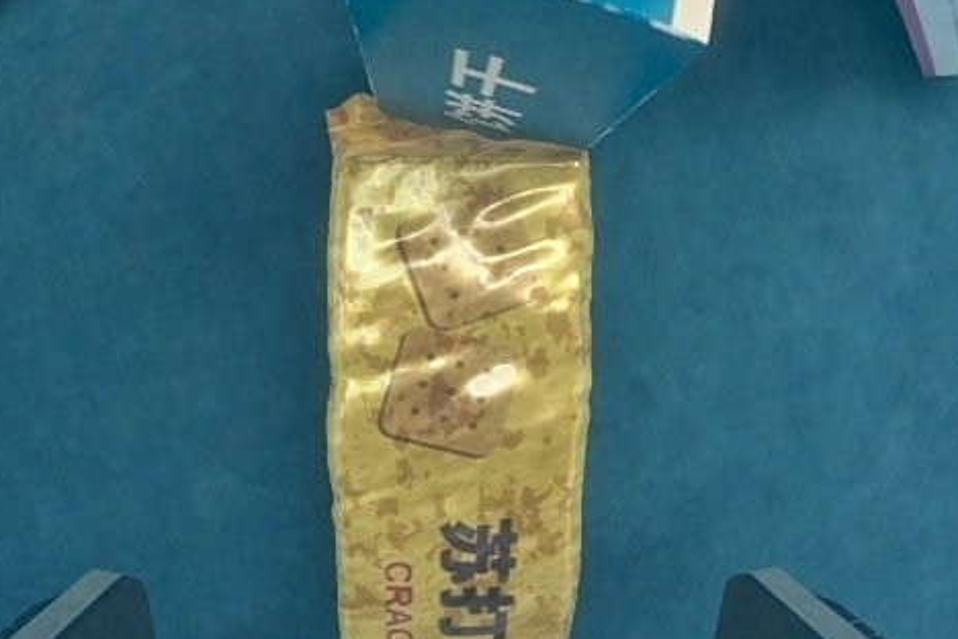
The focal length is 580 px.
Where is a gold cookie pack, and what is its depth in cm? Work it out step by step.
Location: (469, 263)
Endpoints: (327, 434), (585, 433)
Size in pixels = √((585 − 327)² + (434 − 433)²) = 258 px
Real size ≈ 5.4 cm
Depth = focal length × real size / size in pixels = 580 × 5.4 / 258 = 12.1 cm
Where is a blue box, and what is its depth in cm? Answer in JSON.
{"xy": [559, 13], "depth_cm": 6.7}
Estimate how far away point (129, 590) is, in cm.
6.5
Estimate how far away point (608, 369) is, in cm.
15.3
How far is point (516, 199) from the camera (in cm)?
11.6
